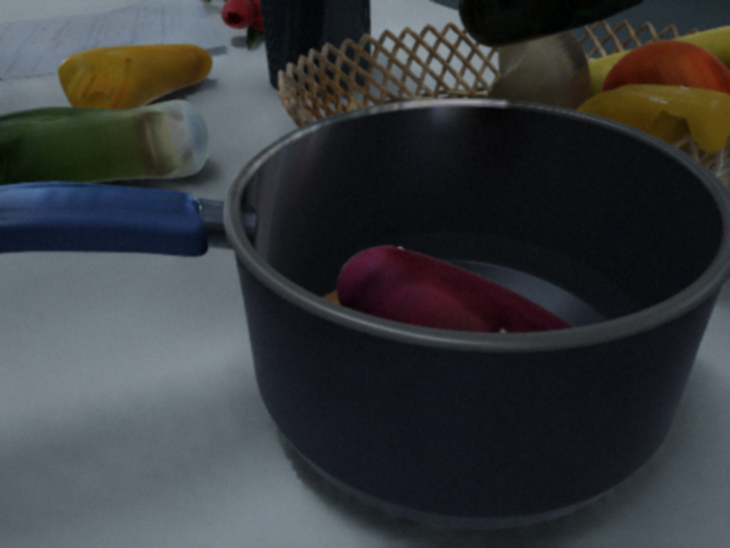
[request] Tell me the distance from the camera to pixel (646,226). (Unit: centimetres) Leave out the unit.
[reply] 24.2
[request] Estimate how far from the lens the tan wicker basket at (292,104) is. (Unit: centimetres) Leave out the unit.
[reply] 34.1
[request] The yellow elongated produce at (150,69) — depth (centimetres)? Leave out the unit.
[reply] 51.6
